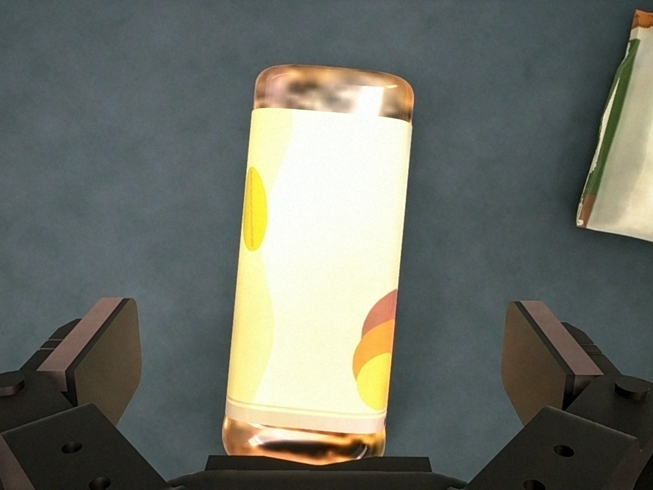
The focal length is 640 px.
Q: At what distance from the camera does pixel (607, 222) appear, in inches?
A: 10.2 in.
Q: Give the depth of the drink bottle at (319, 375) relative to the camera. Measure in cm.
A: 21.8 cm.
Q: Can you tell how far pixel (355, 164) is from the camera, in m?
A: 0.218 m.
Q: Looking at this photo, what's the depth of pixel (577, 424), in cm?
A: 8.6 cm.
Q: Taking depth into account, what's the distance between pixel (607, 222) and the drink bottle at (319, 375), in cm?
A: 13.4 cm.
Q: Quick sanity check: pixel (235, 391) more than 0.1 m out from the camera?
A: Yes.
